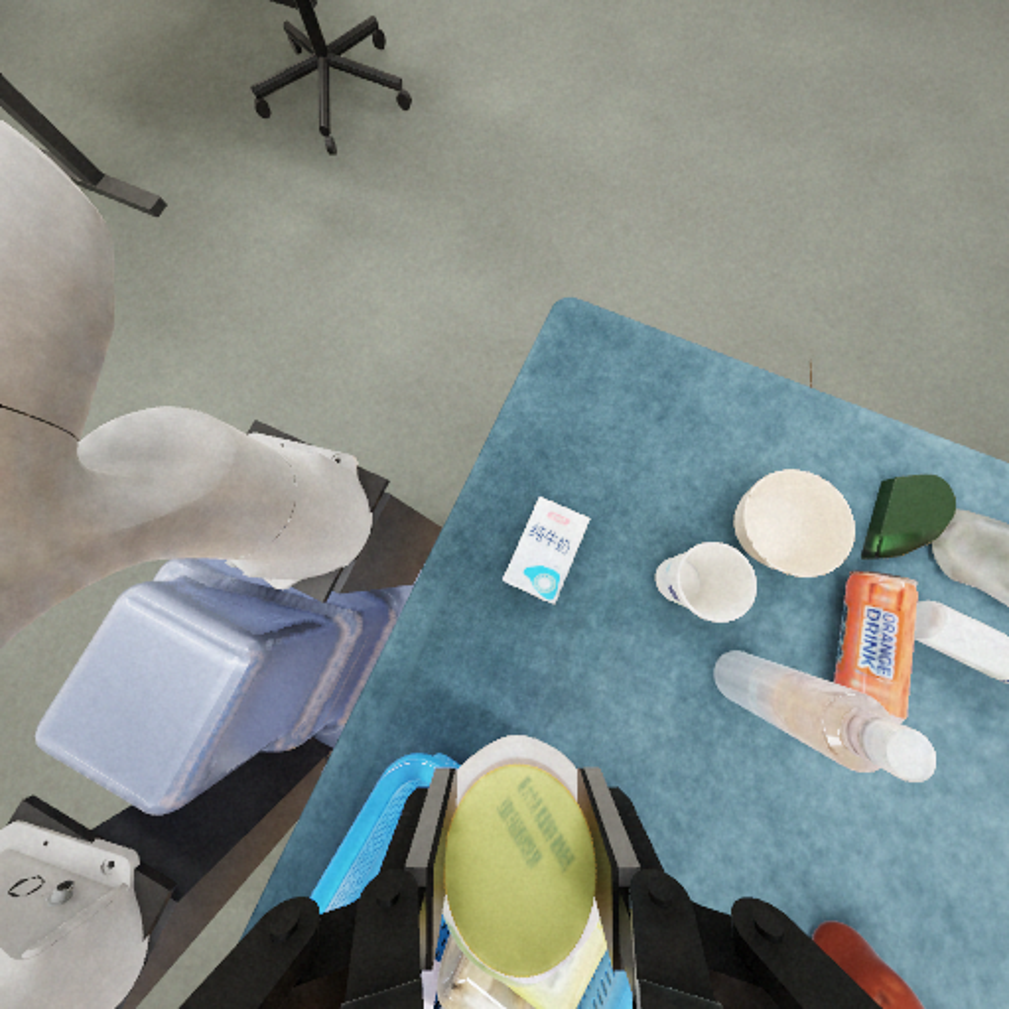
Q: Would a 0.05 m slot accommodate the milk carton at [554, 523] widthwise? True or false?
A: false
Q: Would a 0.3 m slot accommodate the beige bowl at [797, 540] widthwise? True or false?
A: true
Q: How long is the milk carton at [554, 523] in reality? Use a full sentence.
A: The maximum extent of the milk carton at [554, 523] is roughly 0.107 m.
Q: From the camera's point of view, is the beige bowl at [797, 540] or the clear bottle at [753, 682] farther away? Use a full sentence.
A: Of the clear bottle at [753, 682] and the beige bowl at [797, 540], the more distant from the viewpoint is the beige bowl.
Q: Depth to the milk carton at [554, 523], please. Use a full sentence.
A: Measured from the camera, the milk carton at [554, 523] is 0.419 m away.
